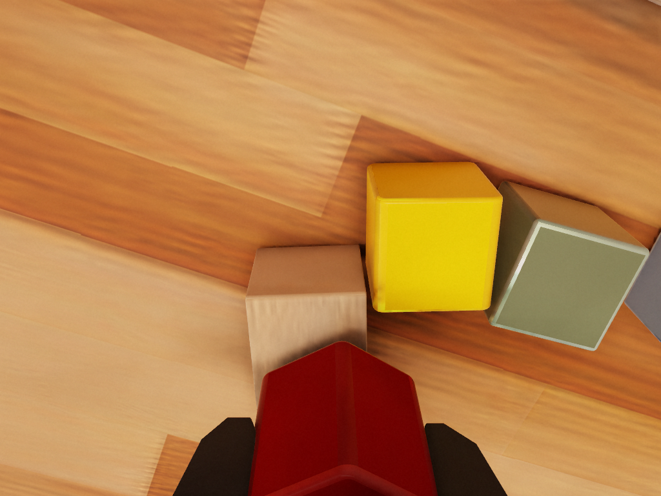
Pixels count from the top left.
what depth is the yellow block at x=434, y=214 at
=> approximately 13.4 centimetres
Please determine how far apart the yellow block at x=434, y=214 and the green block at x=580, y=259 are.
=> approximately 3.7 centimetres
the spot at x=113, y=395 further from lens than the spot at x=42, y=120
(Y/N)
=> Y
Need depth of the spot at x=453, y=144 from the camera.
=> approximately 15.8 centimetres
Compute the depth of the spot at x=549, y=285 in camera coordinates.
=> approximately 14.1 centimetres
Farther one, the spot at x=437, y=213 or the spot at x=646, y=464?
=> the spot at x=646, y=464
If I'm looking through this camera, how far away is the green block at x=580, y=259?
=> approximately 13.9 centimetres
